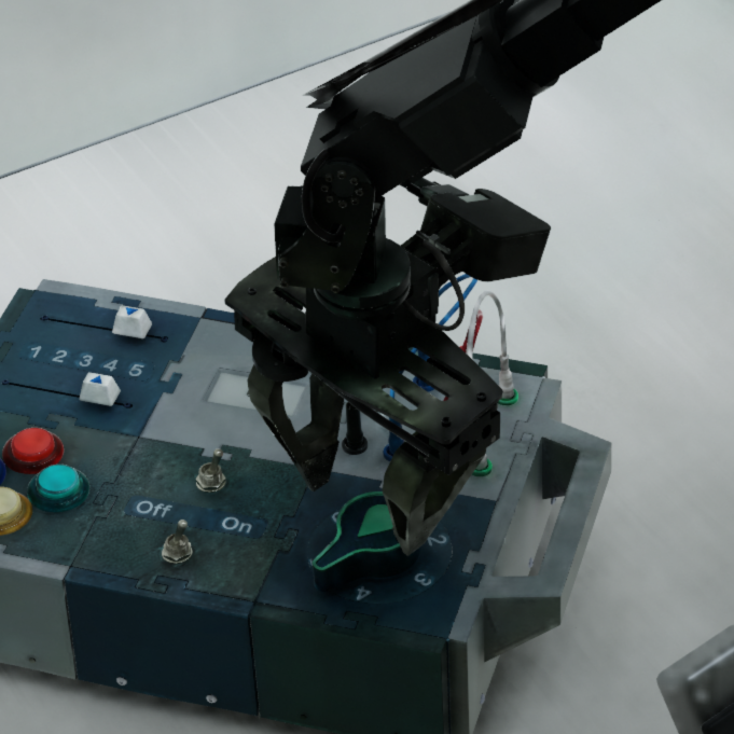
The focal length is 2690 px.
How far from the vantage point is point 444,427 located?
1.24 meters

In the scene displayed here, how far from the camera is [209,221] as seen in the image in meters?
1.73

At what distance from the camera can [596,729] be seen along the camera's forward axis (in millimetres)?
1403

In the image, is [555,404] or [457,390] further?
[555,404]

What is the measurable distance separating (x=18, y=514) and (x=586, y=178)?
0.51 m

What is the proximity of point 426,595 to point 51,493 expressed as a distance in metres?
0.21

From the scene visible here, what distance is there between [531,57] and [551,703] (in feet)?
1.38

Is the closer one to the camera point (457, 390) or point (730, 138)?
point (457, 390)

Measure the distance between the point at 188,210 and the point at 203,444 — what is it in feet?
1.07

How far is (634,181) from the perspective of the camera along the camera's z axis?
1745mm

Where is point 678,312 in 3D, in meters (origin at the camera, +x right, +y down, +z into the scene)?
(0.191, -0.034, 1.647)

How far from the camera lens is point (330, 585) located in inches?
53.33

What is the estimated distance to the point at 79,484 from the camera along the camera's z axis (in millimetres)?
1420

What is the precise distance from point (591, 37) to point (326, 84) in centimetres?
12.2

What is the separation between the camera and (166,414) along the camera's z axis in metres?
1.47

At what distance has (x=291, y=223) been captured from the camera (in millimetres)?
1229

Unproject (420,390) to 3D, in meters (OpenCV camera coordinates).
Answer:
(0.025, 0.011, 1.262)

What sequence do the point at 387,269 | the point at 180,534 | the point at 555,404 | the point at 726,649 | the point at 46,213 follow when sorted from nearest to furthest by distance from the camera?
the point at 726,649
the point at 387,269
the point at 180,534
the point at 555,404
the point at 46,213

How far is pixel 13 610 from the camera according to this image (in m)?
1.40

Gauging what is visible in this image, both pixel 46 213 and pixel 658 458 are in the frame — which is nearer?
pixel 658 458

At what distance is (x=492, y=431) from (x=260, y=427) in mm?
223

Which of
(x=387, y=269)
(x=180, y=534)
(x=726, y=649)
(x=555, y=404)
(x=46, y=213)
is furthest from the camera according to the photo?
(x=46, y=213)

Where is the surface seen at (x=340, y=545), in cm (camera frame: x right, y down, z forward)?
(-1.4, 9.0, 135.7)
